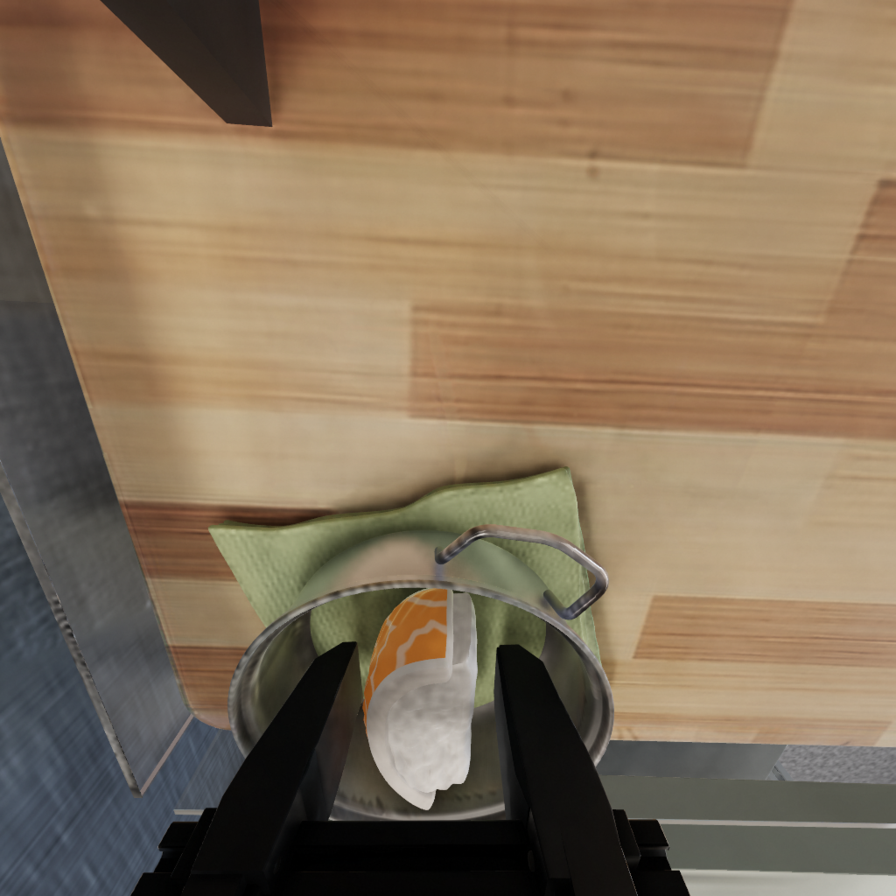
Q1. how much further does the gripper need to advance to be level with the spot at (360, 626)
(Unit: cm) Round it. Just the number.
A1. 1

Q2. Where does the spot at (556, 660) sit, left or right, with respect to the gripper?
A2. right

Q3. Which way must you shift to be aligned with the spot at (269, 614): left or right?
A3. left

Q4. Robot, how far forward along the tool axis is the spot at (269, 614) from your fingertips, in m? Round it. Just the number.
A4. 0.01

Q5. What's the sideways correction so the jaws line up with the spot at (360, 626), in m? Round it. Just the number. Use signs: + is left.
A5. 0.02

